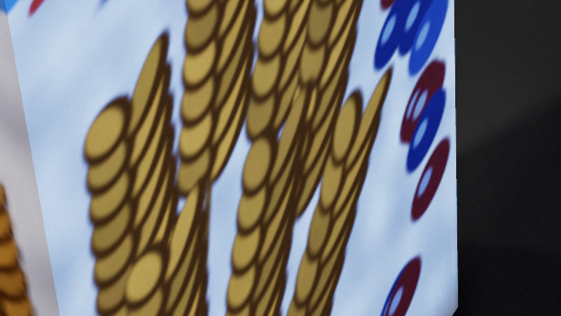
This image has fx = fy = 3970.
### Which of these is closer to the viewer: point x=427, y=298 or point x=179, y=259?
Point x=179, y=259

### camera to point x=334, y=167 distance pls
Around 973 mm

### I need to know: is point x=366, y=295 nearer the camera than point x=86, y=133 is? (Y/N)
N

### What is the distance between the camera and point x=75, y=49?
Around 822 mm

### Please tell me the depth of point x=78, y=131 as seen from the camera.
Around 837 mm

